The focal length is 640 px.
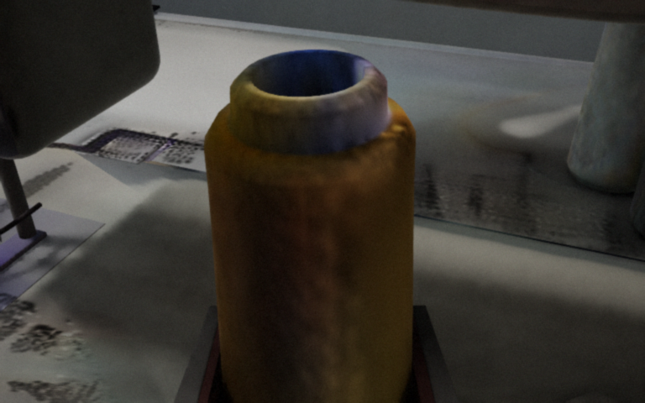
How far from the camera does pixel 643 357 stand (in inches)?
8.55

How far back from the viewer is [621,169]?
0.974ft

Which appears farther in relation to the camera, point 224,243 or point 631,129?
point 631,129

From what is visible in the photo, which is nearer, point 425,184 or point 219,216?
point 219,216

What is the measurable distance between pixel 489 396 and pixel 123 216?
0.180 metres

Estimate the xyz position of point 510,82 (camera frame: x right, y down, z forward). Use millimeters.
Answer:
(125, -79, 423)

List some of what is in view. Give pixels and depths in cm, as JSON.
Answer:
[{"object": "yellow thread cone", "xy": [289, 143], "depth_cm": 10.7}]

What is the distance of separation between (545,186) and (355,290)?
221 millimetres

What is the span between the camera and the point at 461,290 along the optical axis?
0.248 m

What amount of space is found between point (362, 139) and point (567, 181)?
236 mm

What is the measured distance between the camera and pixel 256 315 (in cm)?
12.2

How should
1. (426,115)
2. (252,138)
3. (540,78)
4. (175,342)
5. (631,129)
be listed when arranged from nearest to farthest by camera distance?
(252,138), (175,342), (631,129), (426,115), (540,78)

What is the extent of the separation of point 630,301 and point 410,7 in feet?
1.978

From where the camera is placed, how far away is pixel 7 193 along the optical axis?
263 millimetres

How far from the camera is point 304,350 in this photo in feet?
0.402

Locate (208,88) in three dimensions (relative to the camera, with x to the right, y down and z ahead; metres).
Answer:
(-0.075, -0.075, 0.422)

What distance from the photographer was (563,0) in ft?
0.370

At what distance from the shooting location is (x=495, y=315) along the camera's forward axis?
0.236 meters
